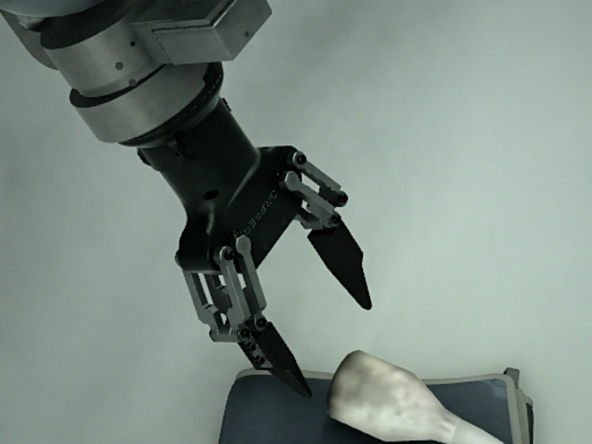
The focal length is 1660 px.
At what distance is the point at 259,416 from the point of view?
993 mm

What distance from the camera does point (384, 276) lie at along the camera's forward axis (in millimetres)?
1091

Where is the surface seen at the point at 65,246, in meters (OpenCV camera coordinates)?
(-0.157, 0.017, 1.129)

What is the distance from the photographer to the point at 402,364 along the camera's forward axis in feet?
3.42

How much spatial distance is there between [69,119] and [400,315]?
0.30 metres

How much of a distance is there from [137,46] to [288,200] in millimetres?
145

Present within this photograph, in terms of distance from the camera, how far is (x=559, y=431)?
39.45 inches

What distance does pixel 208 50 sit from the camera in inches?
31.04

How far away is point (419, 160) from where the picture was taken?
115.6 cm

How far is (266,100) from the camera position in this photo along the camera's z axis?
1.21 metres

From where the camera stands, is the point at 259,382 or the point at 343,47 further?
the point at 343,47

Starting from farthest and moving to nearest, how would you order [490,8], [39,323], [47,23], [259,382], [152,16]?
[490,8]
[39,323]
[259,382]
[47,23]
[152,16]

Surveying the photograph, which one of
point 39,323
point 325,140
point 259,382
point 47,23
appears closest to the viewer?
point 47,23

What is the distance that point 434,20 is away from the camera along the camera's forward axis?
124.8 centimetres

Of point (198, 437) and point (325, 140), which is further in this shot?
point (325, 140)

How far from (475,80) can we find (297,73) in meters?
0.13

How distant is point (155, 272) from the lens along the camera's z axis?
110.8cm

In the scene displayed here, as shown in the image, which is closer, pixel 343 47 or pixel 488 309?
pixel 488 309

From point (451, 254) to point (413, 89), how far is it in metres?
0.16

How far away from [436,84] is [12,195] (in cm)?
31.4

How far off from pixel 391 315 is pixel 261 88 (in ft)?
0.76

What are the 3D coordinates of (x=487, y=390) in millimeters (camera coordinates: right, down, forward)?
(116, 102, 1001)

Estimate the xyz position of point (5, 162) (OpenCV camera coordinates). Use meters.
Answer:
(-0.208, -0.043, 1.186)
